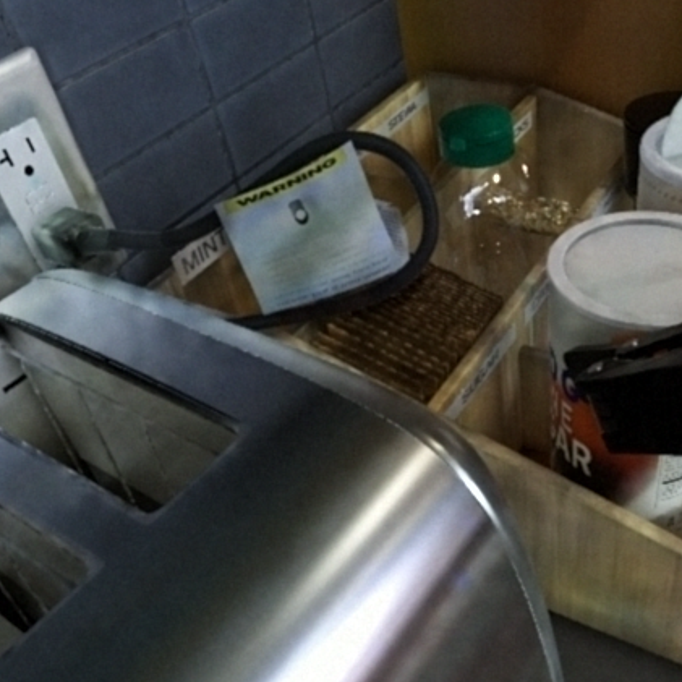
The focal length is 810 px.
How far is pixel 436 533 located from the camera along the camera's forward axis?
0.731 ft

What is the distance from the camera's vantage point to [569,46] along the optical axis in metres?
0.538

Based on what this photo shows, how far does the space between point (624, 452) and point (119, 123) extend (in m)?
0.315

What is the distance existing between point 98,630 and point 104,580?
0.55 inches

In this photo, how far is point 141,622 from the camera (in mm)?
199

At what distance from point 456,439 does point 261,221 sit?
0.525 feet

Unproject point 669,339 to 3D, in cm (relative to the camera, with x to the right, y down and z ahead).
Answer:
(10.2, -0.1, 24.3)

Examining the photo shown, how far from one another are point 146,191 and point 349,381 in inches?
9.92

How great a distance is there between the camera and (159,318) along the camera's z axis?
0.964ft

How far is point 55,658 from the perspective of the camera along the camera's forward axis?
19.5 centimetres

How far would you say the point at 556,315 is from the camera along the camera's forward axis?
313 millimetres

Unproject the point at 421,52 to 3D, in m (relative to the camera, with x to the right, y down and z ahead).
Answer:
(0.062, -0.212, 0.612)

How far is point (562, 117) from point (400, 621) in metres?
0.433

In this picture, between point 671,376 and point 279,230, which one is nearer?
point 671,376

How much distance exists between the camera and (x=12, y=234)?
0.398 m

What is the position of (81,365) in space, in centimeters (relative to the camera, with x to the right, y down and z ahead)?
(-8.8, 0.9, 29.4)

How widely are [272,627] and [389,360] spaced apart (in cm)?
20.3

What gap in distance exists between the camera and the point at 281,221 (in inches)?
14.13

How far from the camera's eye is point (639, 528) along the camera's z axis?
1.053 feet
